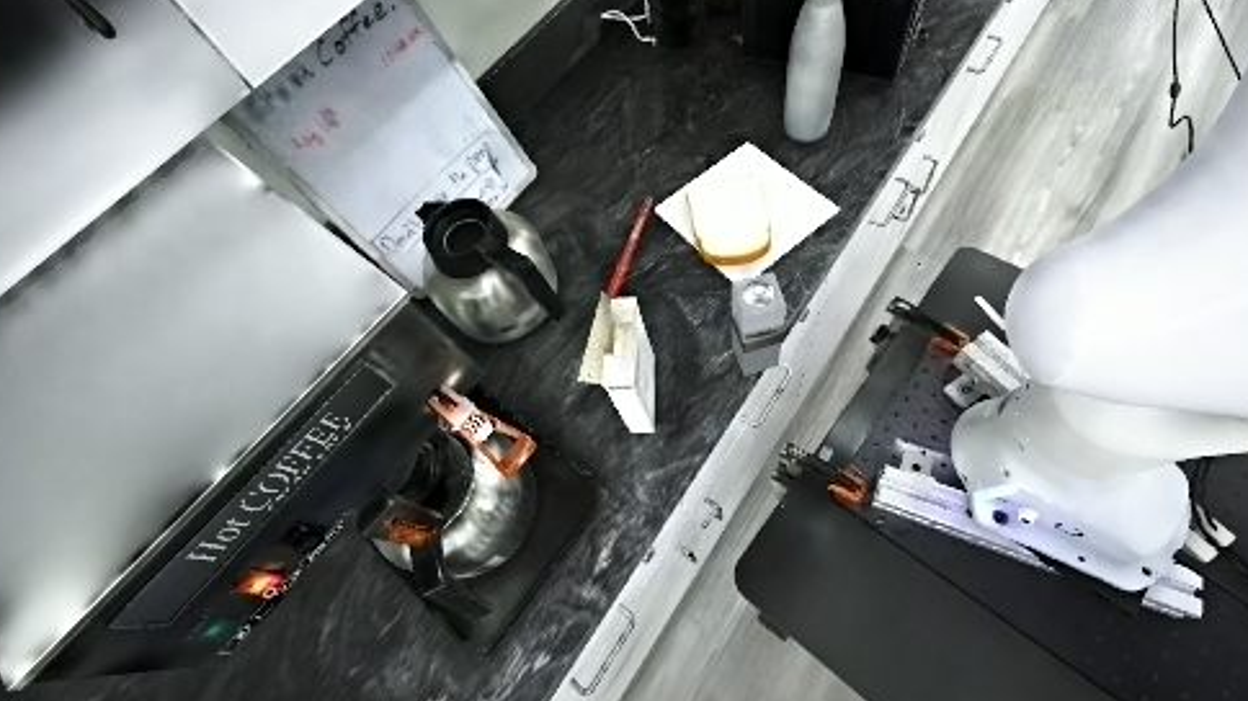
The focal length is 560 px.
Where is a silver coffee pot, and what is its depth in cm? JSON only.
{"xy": [493, 300], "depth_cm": 68.9}
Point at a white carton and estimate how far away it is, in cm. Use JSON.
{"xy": [620, 323], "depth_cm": 56.9}
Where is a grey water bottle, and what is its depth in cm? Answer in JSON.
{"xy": [803, 68], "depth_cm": 73.8}
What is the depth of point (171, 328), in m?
0.295
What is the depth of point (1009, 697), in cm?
59.4
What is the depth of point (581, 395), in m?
0.718
